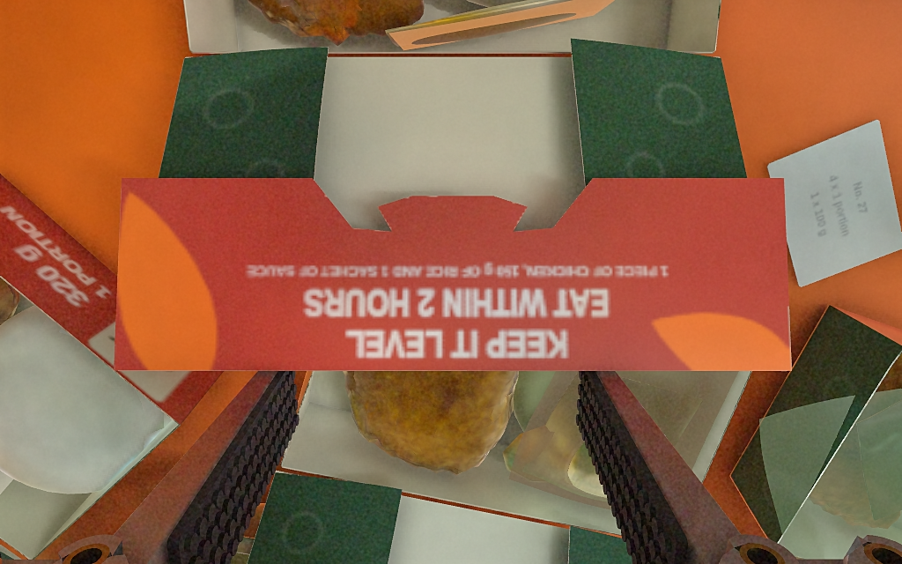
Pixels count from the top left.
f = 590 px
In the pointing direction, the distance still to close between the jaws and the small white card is 0.10 m.
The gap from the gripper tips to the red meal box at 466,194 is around 0.06 m.
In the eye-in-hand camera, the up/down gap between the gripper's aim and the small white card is 0.05 m up.
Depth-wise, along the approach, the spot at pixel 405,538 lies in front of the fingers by 0.04 m.
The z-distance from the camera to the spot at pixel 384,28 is 0.22 m.
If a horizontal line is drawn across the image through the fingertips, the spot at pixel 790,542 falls below it.
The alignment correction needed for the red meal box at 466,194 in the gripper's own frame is 0.01 m right and 0.05 m up.
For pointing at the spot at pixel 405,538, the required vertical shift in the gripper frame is down.
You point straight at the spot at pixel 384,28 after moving 0.02 m left and 0.11 m up.
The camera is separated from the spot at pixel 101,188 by 0.26 m.
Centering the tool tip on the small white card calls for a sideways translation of 0.18 m right.
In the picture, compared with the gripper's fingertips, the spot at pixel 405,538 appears lower.
